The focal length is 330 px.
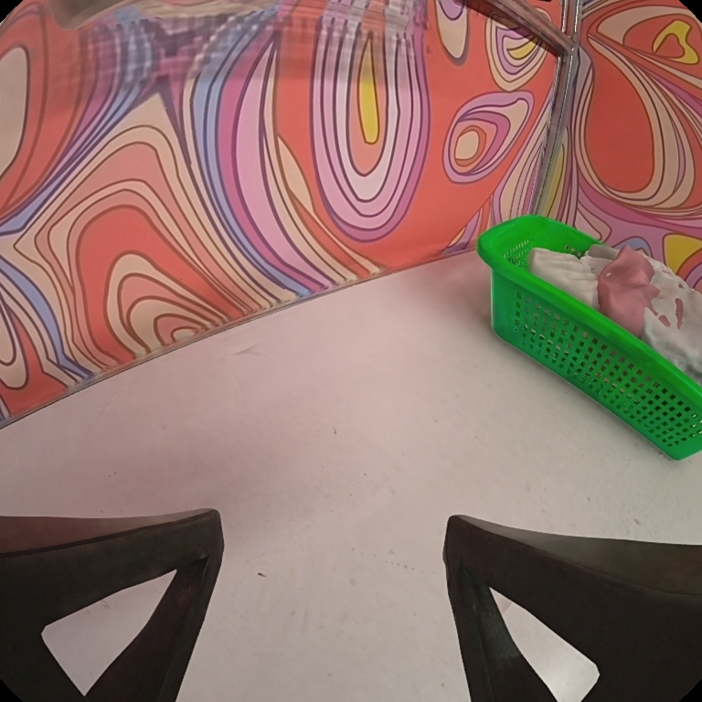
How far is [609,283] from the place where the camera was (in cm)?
25.2

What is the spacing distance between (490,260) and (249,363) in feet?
0.800

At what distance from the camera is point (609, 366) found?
0.241 meters

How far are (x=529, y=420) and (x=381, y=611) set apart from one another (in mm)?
205

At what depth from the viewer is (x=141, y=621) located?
0.426 ft

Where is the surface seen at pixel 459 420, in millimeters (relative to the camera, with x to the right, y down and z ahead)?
(92, 59, 267)

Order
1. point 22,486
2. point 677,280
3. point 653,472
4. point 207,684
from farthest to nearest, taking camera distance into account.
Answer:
point 677,280, point 653,472, point 22,486, point 207,684

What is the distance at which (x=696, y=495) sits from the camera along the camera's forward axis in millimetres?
186

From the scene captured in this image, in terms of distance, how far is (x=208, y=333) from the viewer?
0.355m

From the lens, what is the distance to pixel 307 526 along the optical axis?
0.646 ft

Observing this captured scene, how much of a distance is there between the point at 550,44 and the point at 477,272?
1.635 ft

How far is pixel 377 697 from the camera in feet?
0.372

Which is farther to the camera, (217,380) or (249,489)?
(217,380)

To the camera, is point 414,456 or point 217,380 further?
point 217,380

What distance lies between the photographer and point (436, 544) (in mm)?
190

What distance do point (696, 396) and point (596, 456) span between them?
0.363ft

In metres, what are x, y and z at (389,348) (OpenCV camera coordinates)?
(0.039, -0.002, 0.328)

